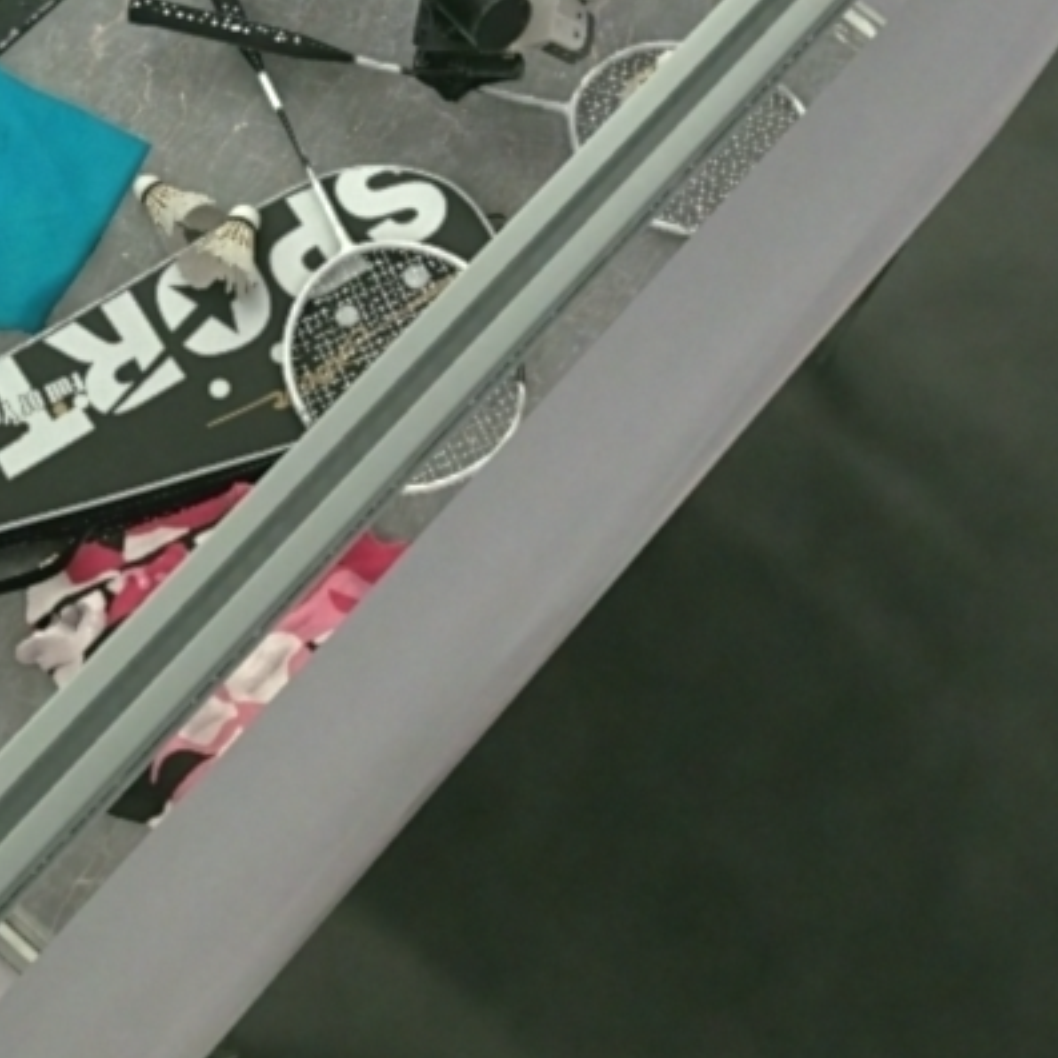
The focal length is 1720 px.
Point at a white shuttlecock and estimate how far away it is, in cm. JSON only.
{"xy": [147, 190], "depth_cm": 157.0}
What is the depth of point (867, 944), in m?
2.197
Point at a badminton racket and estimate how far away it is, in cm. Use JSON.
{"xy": [318, 51], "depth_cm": 159.4}
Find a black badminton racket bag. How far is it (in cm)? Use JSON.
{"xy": [137, 403], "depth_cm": 149.2}
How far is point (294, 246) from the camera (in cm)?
154.6
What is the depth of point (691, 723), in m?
2.262
